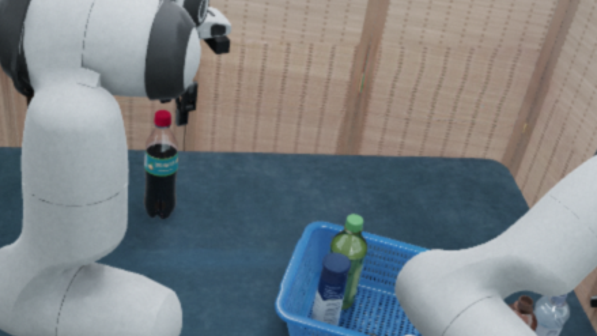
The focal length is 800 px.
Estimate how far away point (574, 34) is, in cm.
218.2
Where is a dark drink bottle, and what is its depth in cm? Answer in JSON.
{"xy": [167, 155], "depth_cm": 152.2}
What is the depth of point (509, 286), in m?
1.052
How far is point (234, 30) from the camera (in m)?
2.268
